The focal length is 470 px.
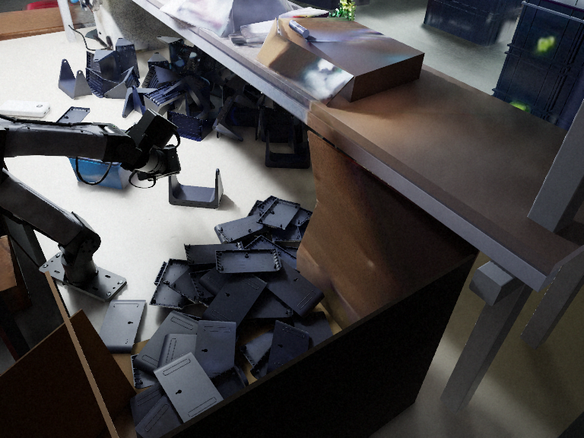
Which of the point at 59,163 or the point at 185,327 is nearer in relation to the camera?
the point at 185,327

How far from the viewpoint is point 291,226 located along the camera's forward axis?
1.225 metres

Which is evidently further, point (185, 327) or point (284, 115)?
point (284, 115)

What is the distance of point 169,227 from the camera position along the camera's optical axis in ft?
3.993

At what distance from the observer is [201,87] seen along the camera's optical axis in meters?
1.633

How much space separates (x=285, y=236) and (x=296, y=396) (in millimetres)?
666

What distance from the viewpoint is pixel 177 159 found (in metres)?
1.096

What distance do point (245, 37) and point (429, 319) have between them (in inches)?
27.18

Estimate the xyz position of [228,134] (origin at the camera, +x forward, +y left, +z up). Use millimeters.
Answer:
(1541, 207, 274)

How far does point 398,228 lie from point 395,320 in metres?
0.195

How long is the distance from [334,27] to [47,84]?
4.378ft

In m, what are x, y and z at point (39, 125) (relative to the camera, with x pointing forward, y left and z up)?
(0.829, 0.443, 0.164)

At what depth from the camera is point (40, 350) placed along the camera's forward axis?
0.696 meters

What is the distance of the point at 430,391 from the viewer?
2.944 ft

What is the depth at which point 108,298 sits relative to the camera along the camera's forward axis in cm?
101.9

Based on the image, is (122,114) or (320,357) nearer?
(320,357)

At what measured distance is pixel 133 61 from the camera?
1832 millimetres
